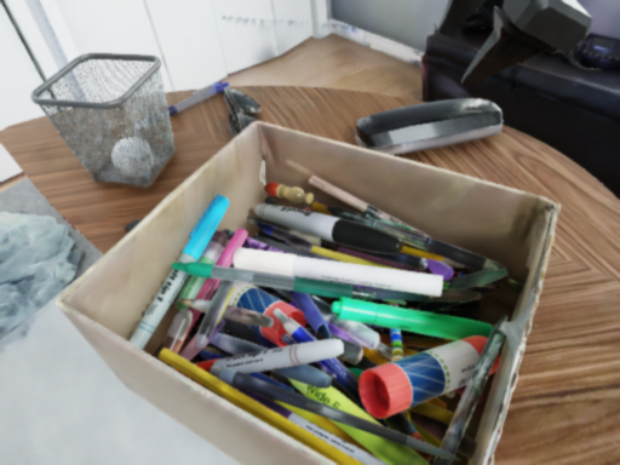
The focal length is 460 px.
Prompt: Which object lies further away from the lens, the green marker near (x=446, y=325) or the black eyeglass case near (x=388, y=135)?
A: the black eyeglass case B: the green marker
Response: A

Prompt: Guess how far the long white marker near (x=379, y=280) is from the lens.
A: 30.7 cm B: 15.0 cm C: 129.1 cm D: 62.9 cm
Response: A

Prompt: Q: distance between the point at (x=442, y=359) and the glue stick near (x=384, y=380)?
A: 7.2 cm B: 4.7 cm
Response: B

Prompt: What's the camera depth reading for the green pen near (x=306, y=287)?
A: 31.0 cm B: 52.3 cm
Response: A

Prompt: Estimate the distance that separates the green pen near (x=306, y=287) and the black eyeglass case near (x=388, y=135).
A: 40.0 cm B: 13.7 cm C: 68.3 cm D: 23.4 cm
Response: D

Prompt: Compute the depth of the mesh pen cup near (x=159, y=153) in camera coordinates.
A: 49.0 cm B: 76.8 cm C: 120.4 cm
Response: A

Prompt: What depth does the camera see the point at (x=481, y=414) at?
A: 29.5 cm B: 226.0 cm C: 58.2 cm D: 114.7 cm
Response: A

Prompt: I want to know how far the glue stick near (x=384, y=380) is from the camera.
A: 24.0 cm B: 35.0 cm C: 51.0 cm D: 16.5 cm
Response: A

